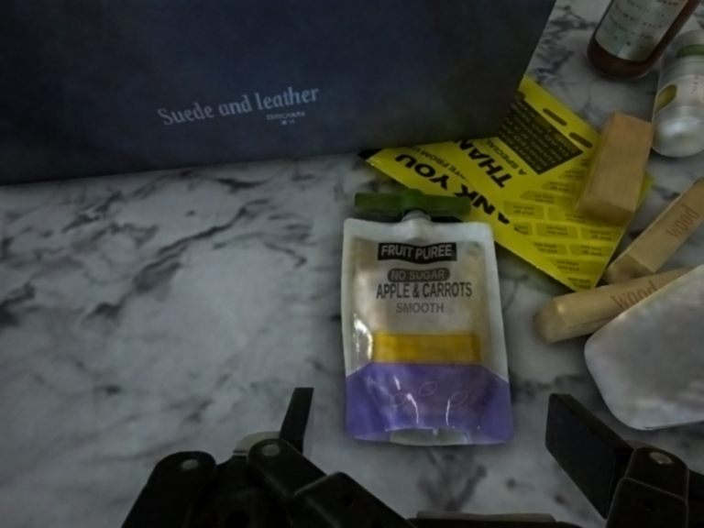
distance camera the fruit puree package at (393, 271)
It's roughly 19.4 cm from the lens.
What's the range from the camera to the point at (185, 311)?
I'd say 20.8 cm.
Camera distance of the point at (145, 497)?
About 8.8 cm.
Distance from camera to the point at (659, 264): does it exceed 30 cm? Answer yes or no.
no
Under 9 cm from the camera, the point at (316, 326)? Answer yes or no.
no
